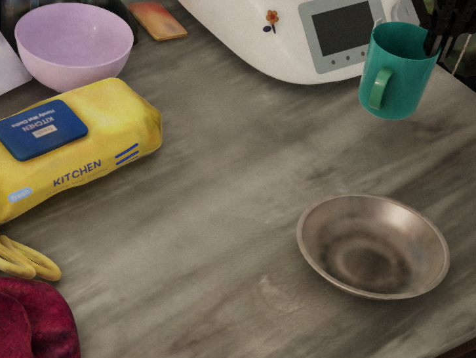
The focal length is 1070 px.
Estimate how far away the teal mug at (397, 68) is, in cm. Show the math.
Real span ≈ 12.2 cm
Edge pixels: (382, 118), (411, 23)
Span in pixels = √((411 − 382)² + (118 − 23)²) = 99 px
Depth = focal length × real span / span in pixels = 1070 × 12.2 / 99 = 131.9 cm
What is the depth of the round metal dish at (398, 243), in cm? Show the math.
Real span ≈ 16.8 cm
Edge pixels: (298, 221), (447, 271)
Span in pixels = √((447 − 298)² + (271 − 221)²) = 157 px
Depth = focal length × real span / span in pixels = 1070 × 16.8 / 157 = 114.5 cm
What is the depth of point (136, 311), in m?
1.110
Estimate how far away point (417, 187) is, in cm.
130.2
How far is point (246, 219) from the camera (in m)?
1.231
